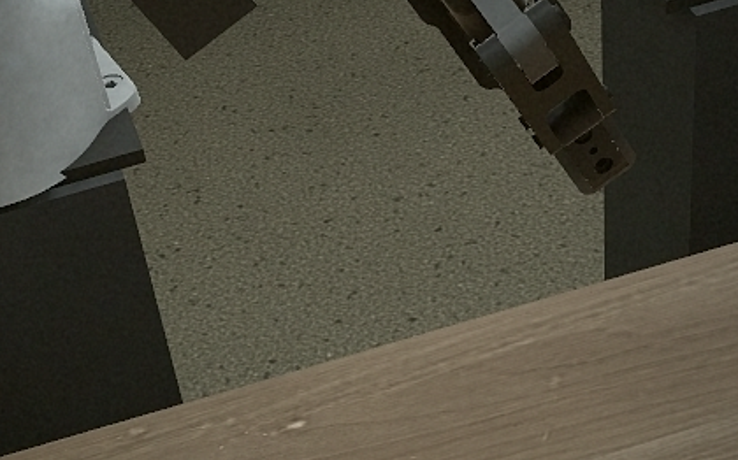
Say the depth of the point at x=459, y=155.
242.9cm.

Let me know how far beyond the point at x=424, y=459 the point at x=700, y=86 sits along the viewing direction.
29.2cm.

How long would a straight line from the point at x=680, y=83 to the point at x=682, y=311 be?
29.0cm.

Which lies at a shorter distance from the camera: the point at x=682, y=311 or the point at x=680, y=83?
The point at x=682, y=311.

